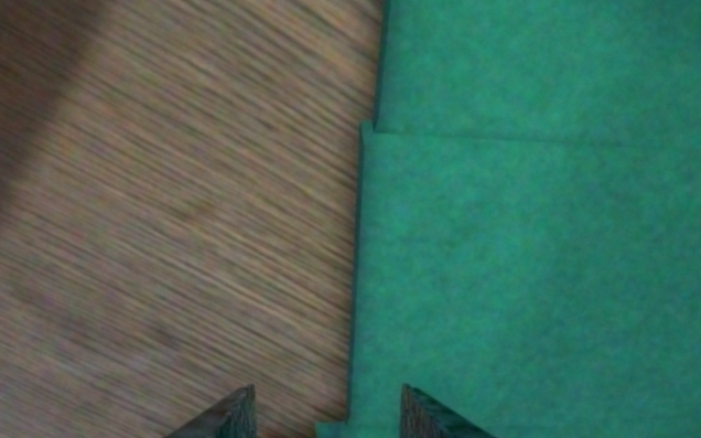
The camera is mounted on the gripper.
Measured from the camera, pixel (234, 105) is 12 cm away.
Measured from the camera, pixel (41, 333) is 13 cm away.
Measured from the camera, pixel (433, 285) is 13 cm away.
